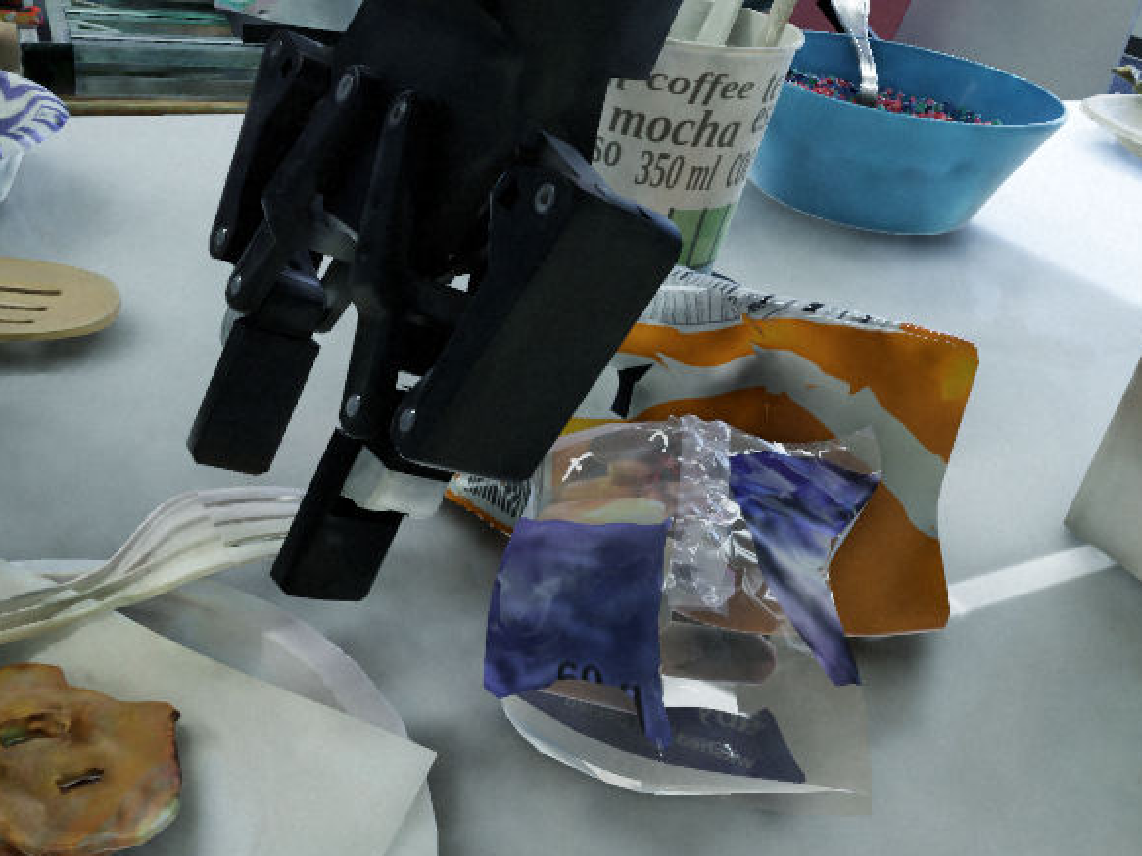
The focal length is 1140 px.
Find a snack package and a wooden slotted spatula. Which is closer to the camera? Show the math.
Snack package: pixel (723, 690), depth ≈ 22.7 cm
Wooden slotted spatula: pixel (6, 310), depth ≈ 37.7 cm
Compare the depths: 22.7 < 37.7
Closer to the camera: snack package
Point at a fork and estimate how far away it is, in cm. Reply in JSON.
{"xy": [169, 553], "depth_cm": 24.9}
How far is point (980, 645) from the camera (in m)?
0.303
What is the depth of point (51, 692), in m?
0.227
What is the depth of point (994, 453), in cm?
39.5
